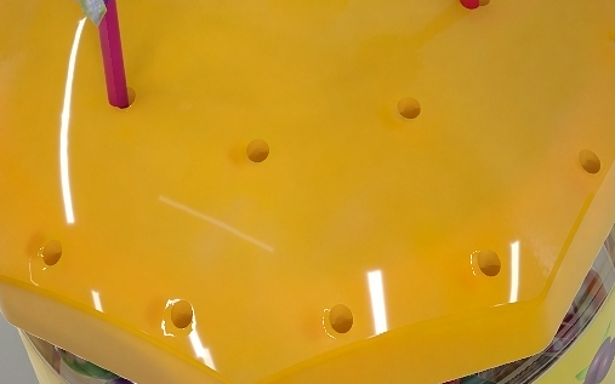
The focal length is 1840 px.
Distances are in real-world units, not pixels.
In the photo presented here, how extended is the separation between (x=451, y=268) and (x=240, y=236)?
0.130ft

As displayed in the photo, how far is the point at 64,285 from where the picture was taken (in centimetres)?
35.3

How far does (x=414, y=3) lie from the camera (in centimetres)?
35.5

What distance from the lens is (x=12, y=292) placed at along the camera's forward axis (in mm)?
363

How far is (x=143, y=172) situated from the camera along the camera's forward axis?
0.348 m

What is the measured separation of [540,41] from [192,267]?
0.266ft

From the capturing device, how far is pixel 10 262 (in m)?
0.360

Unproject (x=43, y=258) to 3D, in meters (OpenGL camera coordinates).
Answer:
(-0.051, -0.013, -0.356)

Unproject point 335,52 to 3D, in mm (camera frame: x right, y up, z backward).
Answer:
(5, 26, -349)

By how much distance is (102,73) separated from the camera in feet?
1.174

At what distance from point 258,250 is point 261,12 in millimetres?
47

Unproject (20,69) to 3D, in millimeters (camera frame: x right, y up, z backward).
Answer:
(-58, 25, -370)

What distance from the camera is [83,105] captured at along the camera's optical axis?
1.171 feet

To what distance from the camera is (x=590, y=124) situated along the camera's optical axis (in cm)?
35.6

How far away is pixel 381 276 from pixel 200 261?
34 mm

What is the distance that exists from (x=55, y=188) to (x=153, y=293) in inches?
1.18

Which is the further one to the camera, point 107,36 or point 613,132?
point 613,132

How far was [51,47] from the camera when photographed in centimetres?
36.7
